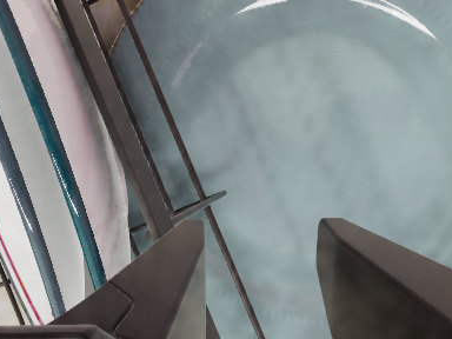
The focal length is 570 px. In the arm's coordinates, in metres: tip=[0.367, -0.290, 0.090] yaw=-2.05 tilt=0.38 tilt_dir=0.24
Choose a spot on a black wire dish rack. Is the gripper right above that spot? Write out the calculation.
Black wire dish rack: pixel (125, 140)
Going straight down, the gripper lands at: (313, 172)
Error right in the image ≈ -0.042 m
Error up in the image ≈ 0.020 m
Image right, in the arm's axes = (cos(yaw), sin(yaw)) = (cos(-2.05), sin(-2.05)) = (-0.461, -0.887)
Image up, in the arm's axes = (-sin(yaw), cos(yaw)) = (0.887, -0.461)
Move = error right * image right + error up * image up = -0.042 * (-0.461, -0.887) + 0.020 * (0.887, -0.461) = (0.037, 0.028) m
Target = tip + move = (0.367, -0.290) + (0.037, 0.028) = (0.404, -0.262) m
Distance to move = sqrt(0.037^2 + 0.028^2) = 0.046 m
Lined up (within 0.02 m)? 0.046 >= 0.02, so no
